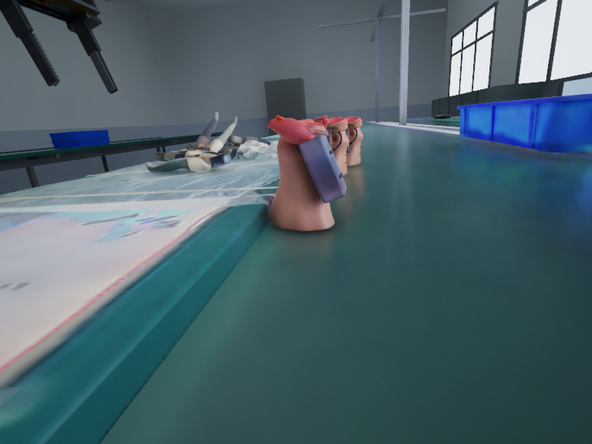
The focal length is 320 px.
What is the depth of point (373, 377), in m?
0.097
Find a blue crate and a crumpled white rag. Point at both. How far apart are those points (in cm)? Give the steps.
Blue crate: at (523, 119), depth ≈ 51.0 cm
Crumpled white rag: at (245, 149), depth ≈ 60.0 cm
Difference in the image plane ≈ 46.5 cm
Depth difference = 60.0 - 51.0 = 9.0 cm
Total distance = √(difference in the image plane² + depth difference²) = √(46.5² + 9.0²) = 47.4 cm
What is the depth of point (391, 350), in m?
0.107
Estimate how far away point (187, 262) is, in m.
0.154
